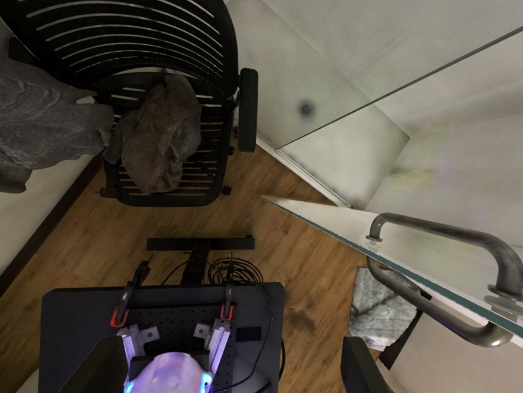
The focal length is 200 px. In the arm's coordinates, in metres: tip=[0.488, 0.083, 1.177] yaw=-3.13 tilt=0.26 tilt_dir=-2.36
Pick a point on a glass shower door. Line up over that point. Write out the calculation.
Glass shower door: at (522, 290)
Where the gripper would land: (224, 186)
Offset right in the picture ~ 0.301 m
Offset up in the picture ~ -0.051 m
Picture right, in the arm's axes = (cos(yaw), sin(yaw)) = (cos(-3.13), sin(-3.13)) = (-1.000, -0.012)
Picture up, in the arm's axes = (-sin(yaw), cos(yaw)) = (0.012, -1.000)
Move = offset right * picture right + offset up * picture up = 0.301 * (-1.000, -0.012) + (-0.051) * (0.012, -1.000) = (-0.302, 0.047) m
New position = tip + move = (0.488, 0.083) + (-0.302, 0.047) = (0.186, 0.130) m
Length of the move = sqrt((-0.302)**2 + 0.047**2) = 0.306 m
Lined up to begin with (within 0.02 m)? 0.306 >= 0.02, so no
